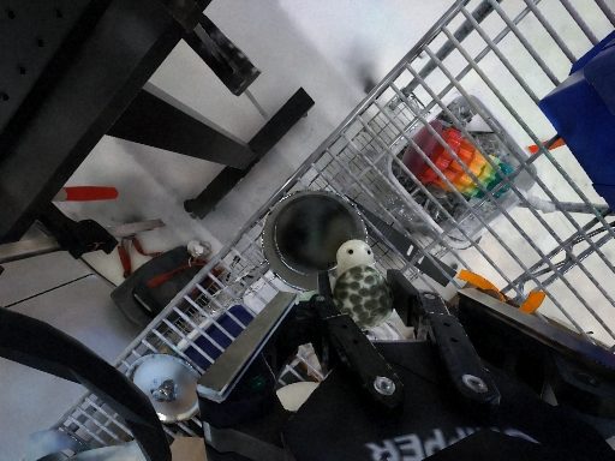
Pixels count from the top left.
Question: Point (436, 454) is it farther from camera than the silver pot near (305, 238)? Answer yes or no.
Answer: No

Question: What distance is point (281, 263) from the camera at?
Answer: 0.232 m.

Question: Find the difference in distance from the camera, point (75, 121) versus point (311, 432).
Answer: Just about 0.124 m.

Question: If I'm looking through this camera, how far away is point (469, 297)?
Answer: Its depth is about 0.110 m.

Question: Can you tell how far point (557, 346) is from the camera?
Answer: Approximately 0.080 m.

